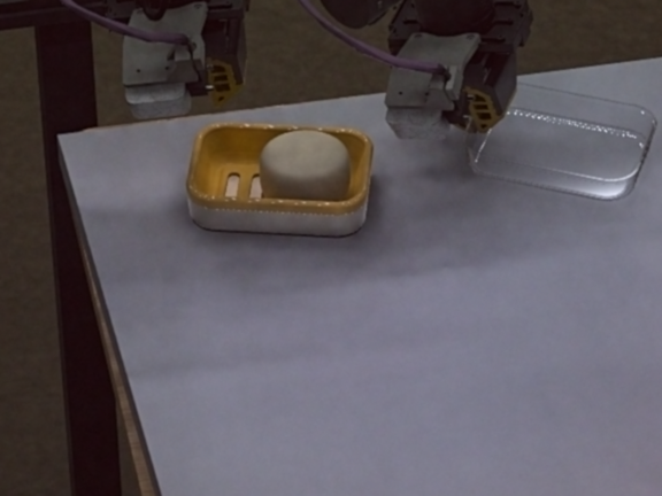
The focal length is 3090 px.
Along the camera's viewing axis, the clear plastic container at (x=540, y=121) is 2.3 meters out.
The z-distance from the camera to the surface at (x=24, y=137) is 3.3 meters.
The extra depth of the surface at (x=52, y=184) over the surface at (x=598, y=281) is 0.4 meters.
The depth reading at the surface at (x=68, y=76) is 2.5 meters.
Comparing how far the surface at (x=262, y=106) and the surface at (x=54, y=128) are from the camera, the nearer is the surface at (x=54, y=128).
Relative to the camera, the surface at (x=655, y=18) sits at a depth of 3.5 meters.
